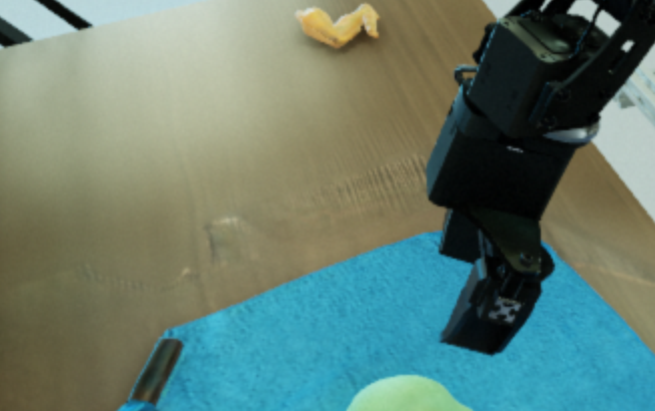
The distance between the lens and the chicken wing at x=327, y=33 is 88.6 cm.
Relative to the camera, the surface at x=167, y=347 sits at a depth of 62.3 cm.
The surface at x=609, y=63 appears at a camera distance of 38.8 cm.
As far as I can tell, the surface at x=59, y=267 is 71.5 cm from the camera.
The distance from the camera to the surface at x=81, y=187 is 78.6 cm.
The depth at the surface at x=301, y=107 is 82.8 cm.
The z-distance from the camera to the surface at x=447, y=253 is 51.0 cm.
